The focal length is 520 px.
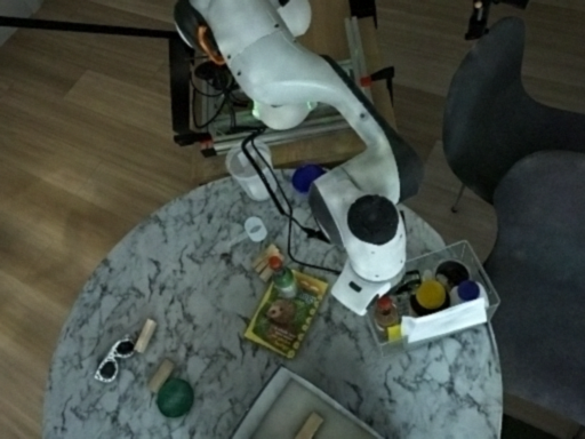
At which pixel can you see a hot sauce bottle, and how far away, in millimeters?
(389,320), 1050 millimeters

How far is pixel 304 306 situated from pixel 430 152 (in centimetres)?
125.4

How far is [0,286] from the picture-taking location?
91.27 inches

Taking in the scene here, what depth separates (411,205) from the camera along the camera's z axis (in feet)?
6.927

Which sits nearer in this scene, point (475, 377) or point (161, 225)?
point (475, 377)

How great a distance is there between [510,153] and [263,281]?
36.41 inches

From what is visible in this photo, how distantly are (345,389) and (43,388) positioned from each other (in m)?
1.479

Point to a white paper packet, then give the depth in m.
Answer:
(433,325), 0.986 m

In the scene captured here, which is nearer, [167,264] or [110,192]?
[167,264]

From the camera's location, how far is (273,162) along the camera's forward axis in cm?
145.5

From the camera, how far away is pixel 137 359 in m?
1.230

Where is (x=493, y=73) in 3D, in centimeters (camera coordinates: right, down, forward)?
(58.6, -42.5, 151.0)

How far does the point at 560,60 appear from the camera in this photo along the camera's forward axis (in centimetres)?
230.4

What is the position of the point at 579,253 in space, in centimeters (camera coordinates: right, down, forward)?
(78.9, 9.3, 141.9)

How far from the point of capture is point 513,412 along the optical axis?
66.55 inches

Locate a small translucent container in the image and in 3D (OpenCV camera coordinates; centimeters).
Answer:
(254, 223), at (-9.8, 1.0, 132.5)

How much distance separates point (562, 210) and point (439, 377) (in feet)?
1.935

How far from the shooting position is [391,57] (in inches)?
98.47

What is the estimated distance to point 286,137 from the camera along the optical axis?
1455 mm

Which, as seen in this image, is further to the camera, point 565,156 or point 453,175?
point 453,175
